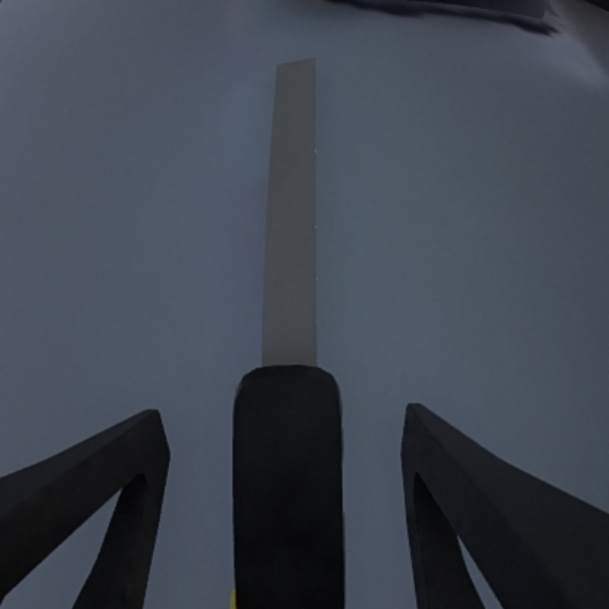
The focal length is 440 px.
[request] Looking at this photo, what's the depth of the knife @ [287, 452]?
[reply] It's roughly 88 mm from the lens.
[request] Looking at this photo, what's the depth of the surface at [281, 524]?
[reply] It's roughly 83 mm from the lens.
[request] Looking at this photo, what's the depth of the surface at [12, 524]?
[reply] It's roughly 41 mm from the lens.
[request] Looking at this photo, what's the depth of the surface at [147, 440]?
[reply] It's roughly 84 mm from the lens.
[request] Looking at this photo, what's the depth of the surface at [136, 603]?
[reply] It's roughly 69 mm from the lens.
